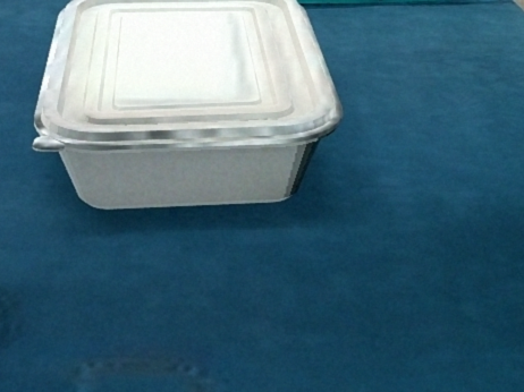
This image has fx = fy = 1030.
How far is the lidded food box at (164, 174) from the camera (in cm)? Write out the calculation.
Actual size ≈ 10.0 cm
Edge pixels: (72, 181), (309, 165)
Size in pixels = √((309 - 72)² + (181 - 165)²) = 238 px
Depth = focal length × actual size / size in pixels = 1030 × 10.0 / 238 = 43.3 cm
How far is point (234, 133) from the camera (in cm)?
41.2
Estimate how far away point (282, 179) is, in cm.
43.5
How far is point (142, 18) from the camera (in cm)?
52.8
